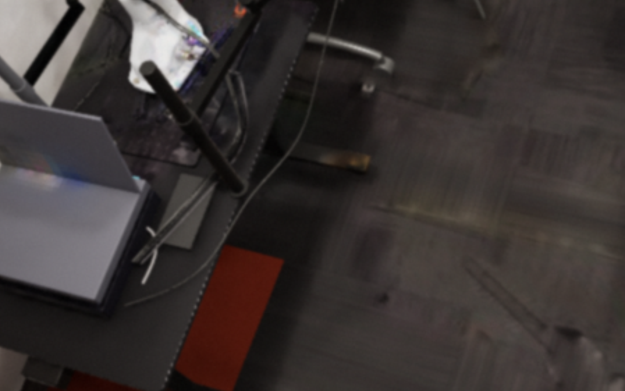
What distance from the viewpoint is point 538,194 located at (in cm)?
290.1

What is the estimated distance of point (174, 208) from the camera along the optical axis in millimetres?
2255

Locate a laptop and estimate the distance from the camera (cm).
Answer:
(85, 187), 225.0 cm

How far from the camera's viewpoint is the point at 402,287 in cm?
289.3

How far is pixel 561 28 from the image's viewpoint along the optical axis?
10.266 ft

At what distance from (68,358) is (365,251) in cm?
107.5

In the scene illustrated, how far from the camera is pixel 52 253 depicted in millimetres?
2195

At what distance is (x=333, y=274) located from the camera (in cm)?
297.4

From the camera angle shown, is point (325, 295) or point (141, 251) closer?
point (141, 251)

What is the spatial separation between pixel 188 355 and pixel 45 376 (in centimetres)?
83.0

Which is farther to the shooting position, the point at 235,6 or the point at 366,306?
the point at 366,306

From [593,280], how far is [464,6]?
1.065 metres

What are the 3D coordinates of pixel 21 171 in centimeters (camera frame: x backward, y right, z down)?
(-231.7, -67.3, -5.5)

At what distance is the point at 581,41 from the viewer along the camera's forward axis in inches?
121.61

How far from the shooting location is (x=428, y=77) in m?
3.189

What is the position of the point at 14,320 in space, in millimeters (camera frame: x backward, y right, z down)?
(-2258, -672, 284)

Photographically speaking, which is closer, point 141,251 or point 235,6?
point 141,251

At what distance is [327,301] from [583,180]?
0.846 m
